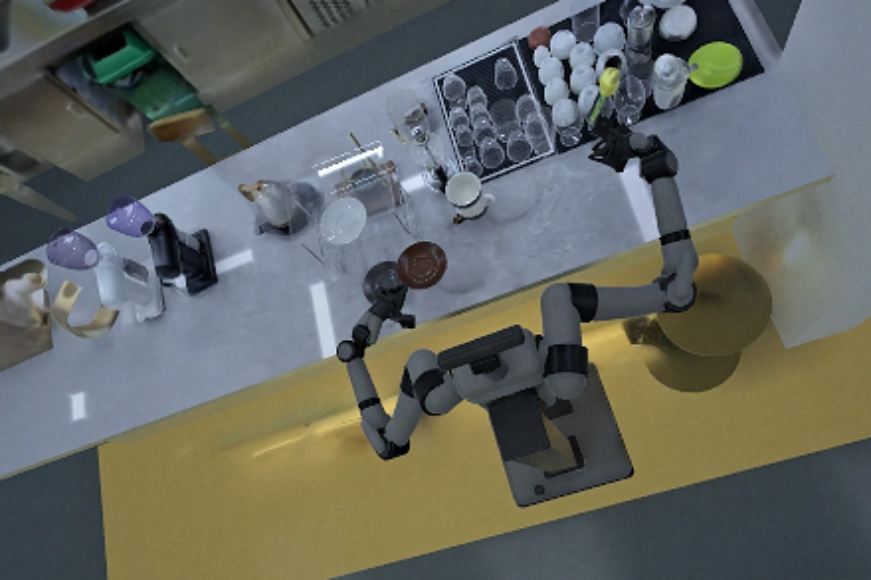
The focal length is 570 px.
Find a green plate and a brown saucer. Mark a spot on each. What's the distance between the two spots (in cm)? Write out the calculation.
Green plate: pixel (715, 70), depth ≈ 163.5 cm
Brown saucer: pixel (416, 266), depth ≈ 168.5 cm
Offset in the image plane ≈ 102.8 cm
Depth offset = 168.5 - 163.5 = 5.0 cm
Total distance = sqrt(offset in the image plane^2 + depth offset^2) = sqrt(102.8^2 + 5.0^2) = 102.9 cm
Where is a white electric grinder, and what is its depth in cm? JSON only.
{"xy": [107, 268], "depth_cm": 191.8}
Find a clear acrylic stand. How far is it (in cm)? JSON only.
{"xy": [349, 196], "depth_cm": 160.8}
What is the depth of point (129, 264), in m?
2.02
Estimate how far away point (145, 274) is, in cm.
207.8
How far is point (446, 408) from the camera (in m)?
1.27
